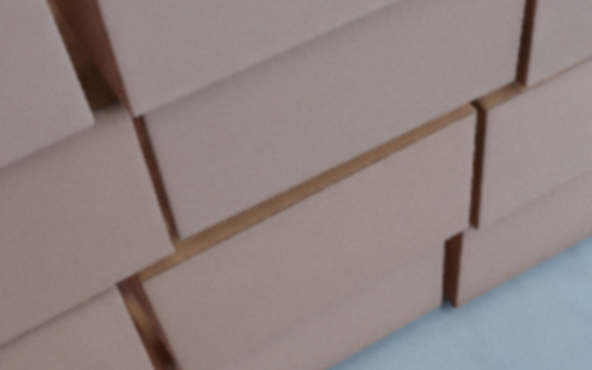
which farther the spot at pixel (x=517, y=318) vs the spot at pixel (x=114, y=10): The spot at pixel (x=517, y=318)
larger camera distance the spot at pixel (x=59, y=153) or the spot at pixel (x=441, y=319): The spot at pixel (x=441, y=319)
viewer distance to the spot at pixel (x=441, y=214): 0.656 metres
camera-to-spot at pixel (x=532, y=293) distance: 0.796 metres
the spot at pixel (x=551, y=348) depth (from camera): 0.760 metres
